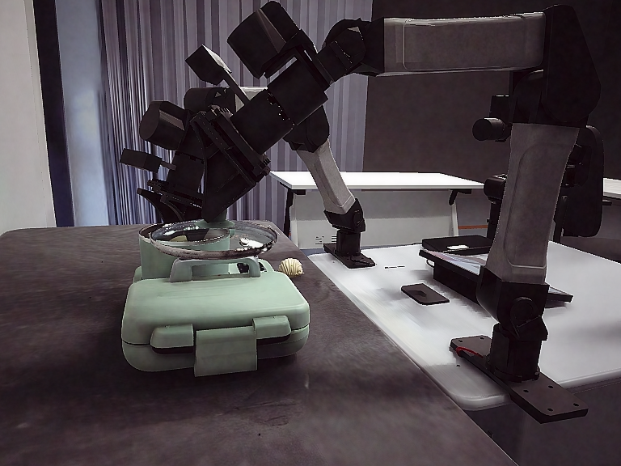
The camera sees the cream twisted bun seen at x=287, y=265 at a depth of 40.1 inches.
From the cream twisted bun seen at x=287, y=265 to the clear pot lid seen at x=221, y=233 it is 19.1 inches.
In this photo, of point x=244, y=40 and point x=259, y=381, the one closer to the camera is point x=244, y=40.
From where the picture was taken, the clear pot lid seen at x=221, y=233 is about 21.3 inches away.
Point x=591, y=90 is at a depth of 20.2 inches.
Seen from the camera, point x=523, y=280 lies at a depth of 22.7 inches.
